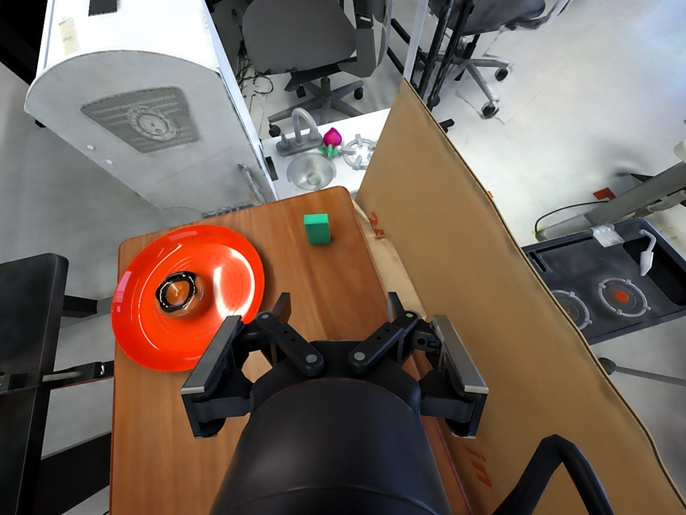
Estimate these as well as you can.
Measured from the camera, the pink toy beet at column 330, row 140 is 74.4 cm away.
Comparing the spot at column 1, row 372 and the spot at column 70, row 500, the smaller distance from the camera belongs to the spot at column 1, row 372.
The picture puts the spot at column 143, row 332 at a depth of 28.4 cm.
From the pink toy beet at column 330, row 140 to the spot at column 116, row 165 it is 54.1 cm.
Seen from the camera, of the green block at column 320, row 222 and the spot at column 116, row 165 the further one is the spot at column 116, row 165.
